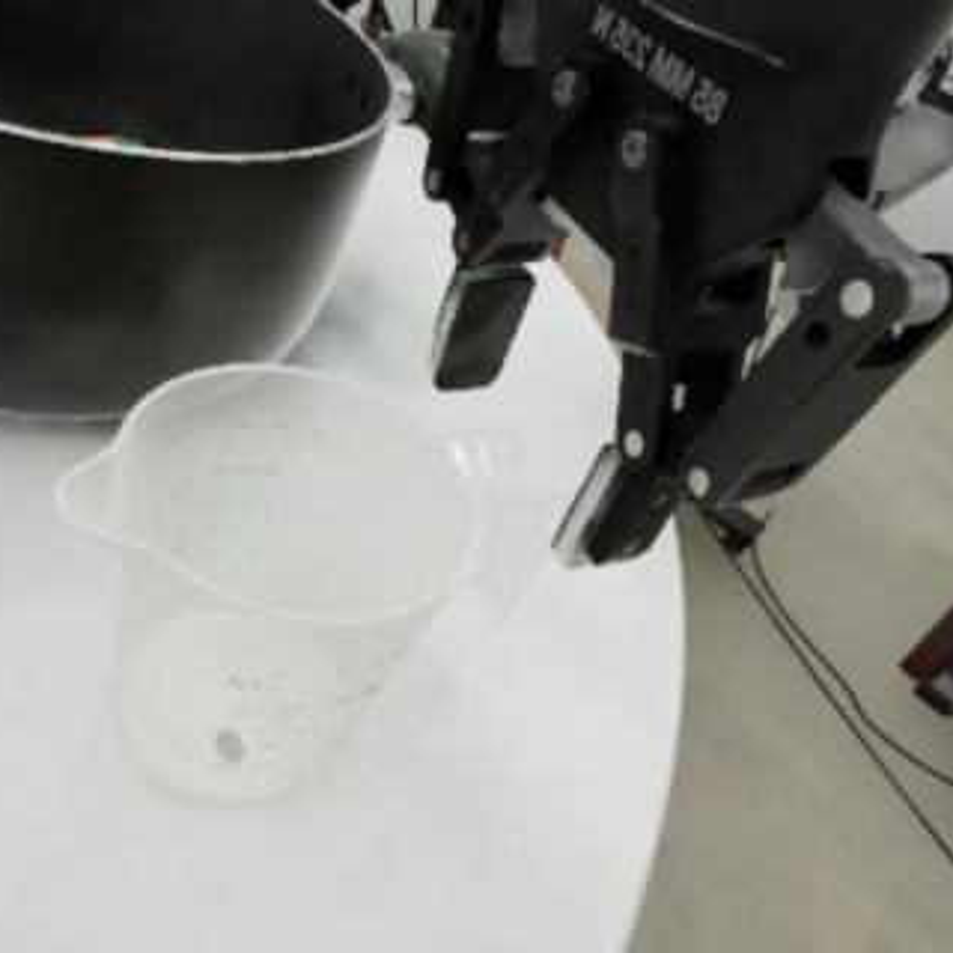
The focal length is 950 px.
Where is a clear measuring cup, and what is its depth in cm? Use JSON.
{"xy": [212, 653], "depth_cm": 19.3}
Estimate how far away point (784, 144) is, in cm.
15.8
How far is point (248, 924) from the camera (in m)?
0.22
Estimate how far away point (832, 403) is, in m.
0.17
